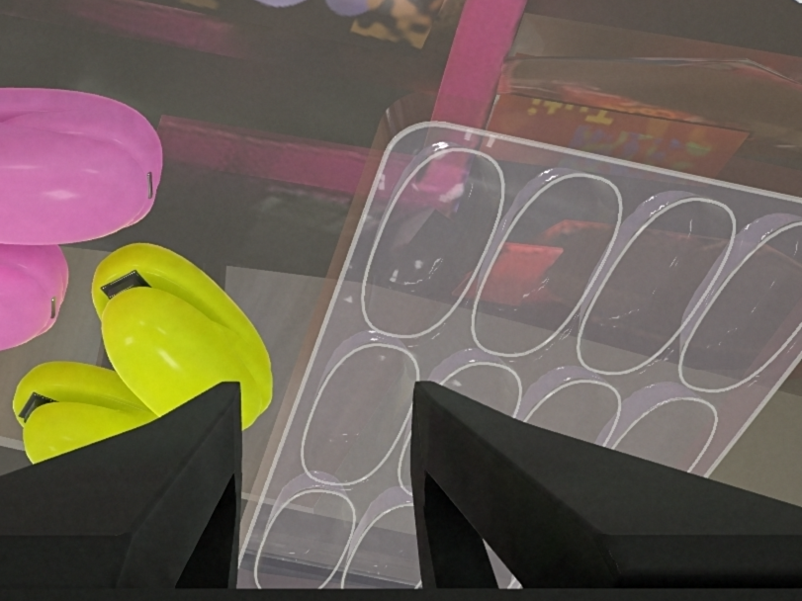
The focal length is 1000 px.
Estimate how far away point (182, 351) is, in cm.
23.9
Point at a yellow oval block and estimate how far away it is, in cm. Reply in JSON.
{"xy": [175, 354], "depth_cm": 23.9}
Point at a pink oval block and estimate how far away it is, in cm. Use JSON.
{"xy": [66, 167], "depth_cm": 20.7}
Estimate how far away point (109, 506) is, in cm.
7.2
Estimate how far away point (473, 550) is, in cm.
12.3
